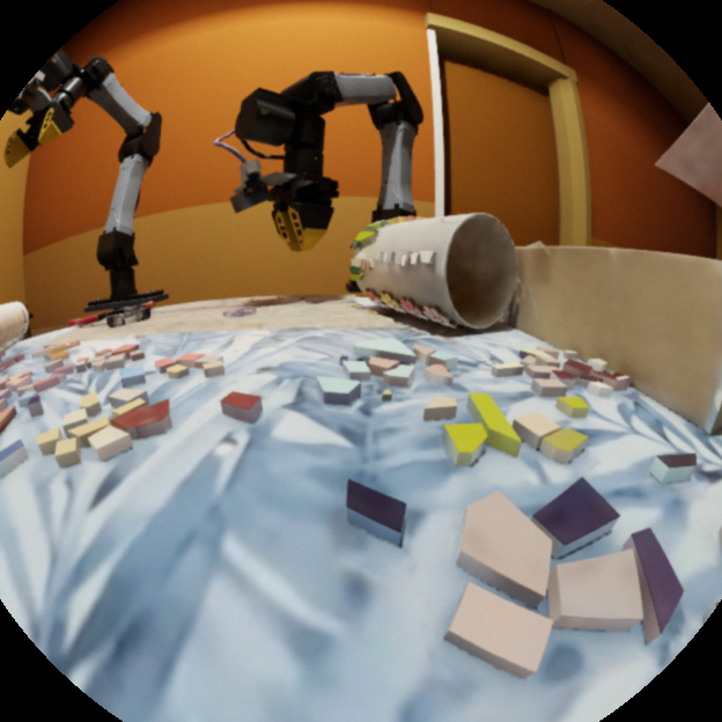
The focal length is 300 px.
Q1. Estimate how far from the lens the spot at (368,287) is. I need it in cm. No need to be exact.
A1. 33

Q2. Estimate how far from the lens the mosaic covered cylinder at (413,270) is. I need it in cm. No need to be exact.
A2. 24

Q3. Estimate how far from the lens the spot at (446,219) is. I need it in cm. No need to be exact.
A3. 23

